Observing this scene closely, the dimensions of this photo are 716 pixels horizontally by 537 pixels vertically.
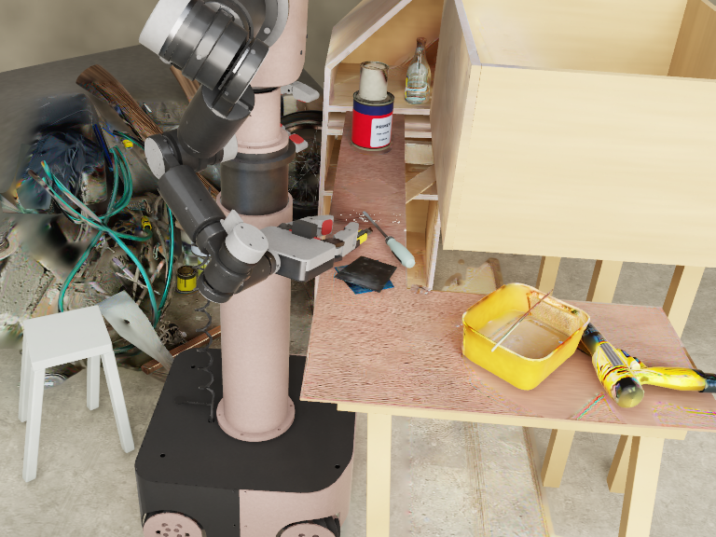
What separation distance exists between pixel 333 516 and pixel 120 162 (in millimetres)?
1269

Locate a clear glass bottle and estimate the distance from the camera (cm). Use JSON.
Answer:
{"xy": [419, 74], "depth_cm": 231.7}

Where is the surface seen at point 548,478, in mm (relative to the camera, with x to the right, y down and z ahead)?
(509, 561, 2121)

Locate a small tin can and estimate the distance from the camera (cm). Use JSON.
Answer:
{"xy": [377, 81], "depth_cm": 197.1}

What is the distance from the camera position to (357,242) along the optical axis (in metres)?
1.63

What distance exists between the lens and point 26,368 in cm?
211.2

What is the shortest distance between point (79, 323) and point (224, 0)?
120.4 centimetres

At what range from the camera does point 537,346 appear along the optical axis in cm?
136.1

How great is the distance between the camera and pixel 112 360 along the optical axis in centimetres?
201.7

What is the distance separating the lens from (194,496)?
69.71 inches

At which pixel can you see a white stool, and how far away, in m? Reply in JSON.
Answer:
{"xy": [63, 329], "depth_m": 2.031}

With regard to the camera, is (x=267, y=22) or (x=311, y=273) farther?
(x=311, y=273)

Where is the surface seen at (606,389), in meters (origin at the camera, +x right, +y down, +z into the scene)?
(0.397, 0.193, 1.270)

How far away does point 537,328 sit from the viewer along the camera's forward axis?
4.608 ft

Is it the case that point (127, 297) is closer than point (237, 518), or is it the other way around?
point (237, 518)

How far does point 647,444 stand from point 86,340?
1.35 meters

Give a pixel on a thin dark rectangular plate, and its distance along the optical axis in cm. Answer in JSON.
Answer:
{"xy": [379, 275], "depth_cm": 154.3}

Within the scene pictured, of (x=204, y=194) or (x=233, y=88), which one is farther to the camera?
(x=204, y=194)

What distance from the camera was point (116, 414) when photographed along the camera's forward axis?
2.09m

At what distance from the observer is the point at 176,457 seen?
1.82 m

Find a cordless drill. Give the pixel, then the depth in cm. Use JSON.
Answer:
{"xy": [620, 376], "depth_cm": 125.3}

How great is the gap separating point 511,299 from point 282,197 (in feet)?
1.65
